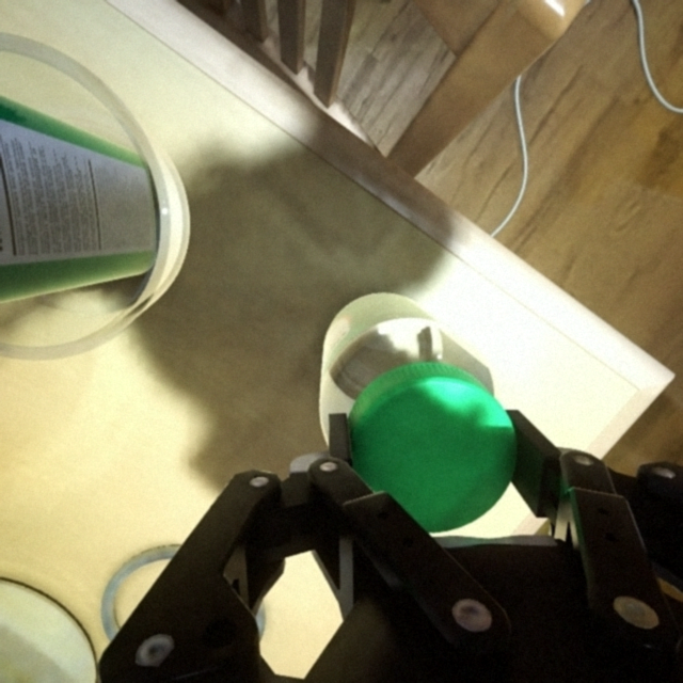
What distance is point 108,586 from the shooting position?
34.4cm

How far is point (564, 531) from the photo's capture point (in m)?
0.103

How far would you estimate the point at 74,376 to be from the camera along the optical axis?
12.16 inches

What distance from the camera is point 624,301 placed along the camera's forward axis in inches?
43.59

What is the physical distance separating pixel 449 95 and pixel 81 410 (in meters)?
0.328

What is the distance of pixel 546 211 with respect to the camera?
1046mm

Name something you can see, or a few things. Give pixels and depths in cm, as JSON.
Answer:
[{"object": "metal paper towel holder", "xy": [165, 552], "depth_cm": 33.7}]

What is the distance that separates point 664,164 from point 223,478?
1.226 meters

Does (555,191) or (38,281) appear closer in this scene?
(38,281)

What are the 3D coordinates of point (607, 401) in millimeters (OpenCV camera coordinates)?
(200, 45, 323)

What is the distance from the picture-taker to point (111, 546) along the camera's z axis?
0.344m

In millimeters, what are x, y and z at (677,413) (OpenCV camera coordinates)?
(927, 199, 1190)

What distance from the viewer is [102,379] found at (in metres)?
0.310

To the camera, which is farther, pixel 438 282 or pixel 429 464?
pixel 438 282

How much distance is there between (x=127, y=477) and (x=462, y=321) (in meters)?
0.277

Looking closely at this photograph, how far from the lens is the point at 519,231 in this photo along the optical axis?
1056 millimetres

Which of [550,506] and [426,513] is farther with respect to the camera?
[426,513]
